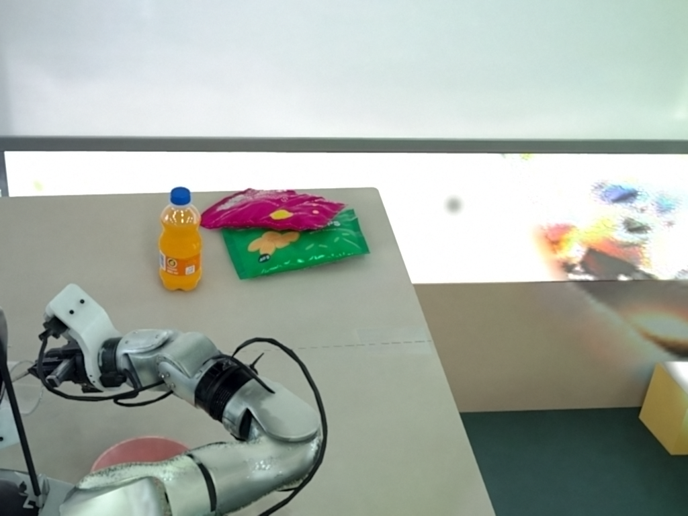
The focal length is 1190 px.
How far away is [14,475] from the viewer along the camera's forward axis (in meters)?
1.010

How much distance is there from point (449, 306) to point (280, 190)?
70.5cm

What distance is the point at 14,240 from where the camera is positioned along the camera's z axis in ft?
5.831

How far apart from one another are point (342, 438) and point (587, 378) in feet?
4.164

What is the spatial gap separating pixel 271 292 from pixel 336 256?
118mm

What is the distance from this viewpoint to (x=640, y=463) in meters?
2.586

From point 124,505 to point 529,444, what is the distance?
173.5cm

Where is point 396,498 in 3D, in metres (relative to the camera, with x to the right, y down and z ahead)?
(0.063, 0.290, 1.436)

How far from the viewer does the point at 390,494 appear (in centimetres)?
144.0

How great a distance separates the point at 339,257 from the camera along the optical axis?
5.828 ft

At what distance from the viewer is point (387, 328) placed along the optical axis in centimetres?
168.5

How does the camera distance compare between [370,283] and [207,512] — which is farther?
[370,283]

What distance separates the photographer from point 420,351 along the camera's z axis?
5.419 feet

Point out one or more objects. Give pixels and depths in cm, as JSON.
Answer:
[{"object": "orange drink bottle", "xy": [185, 252], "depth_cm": 166.6}, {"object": "pink snack bag", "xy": [299, 211], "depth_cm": 181.2}]

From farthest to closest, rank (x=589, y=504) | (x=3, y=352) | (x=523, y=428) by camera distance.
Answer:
(x=523, y=428), (x=589, y=504), (x=3, y=352)

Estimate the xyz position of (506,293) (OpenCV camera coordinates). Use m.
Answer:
(0.337, 0.073, 2.468)

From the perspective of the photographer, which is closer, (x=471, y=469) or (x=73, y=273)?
(x=471, y=469)

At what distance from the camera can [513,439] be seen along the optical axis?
8.572 ft
